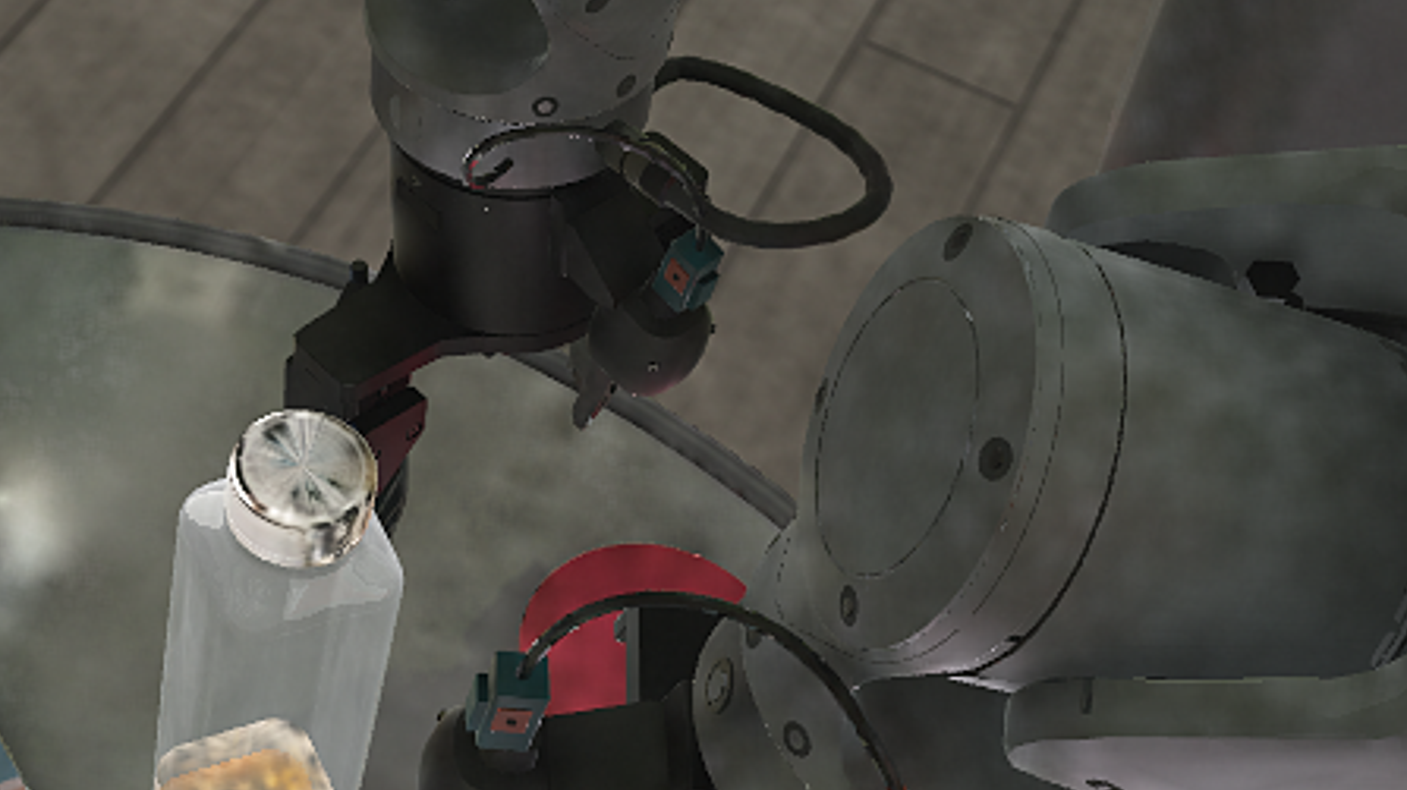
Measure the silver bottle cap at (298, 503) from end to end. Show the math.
True size ≈ 4.0 cm
Opposite edges: (291, 566), (310, 412)
Size in the image = √((310 − 291)² + (566 − 412)²) = 155 px
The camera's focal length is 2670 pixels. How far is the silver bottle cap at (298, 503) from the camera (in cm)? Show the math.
Depth = focal length × true size ÷ size in the image = 2670 × 4.0 ÷ 155 = 68.9 cm
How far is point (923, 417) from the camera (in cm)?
43.7
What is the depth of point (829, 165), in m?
2.061
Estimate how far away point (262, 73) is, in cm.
204.0
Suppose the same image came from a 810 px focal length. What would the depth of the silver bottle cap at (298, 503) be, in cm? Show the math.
Depth = focal length × true size ÷ size in the image = 810 × 4.0 ÷ 155 = 20.9 cm
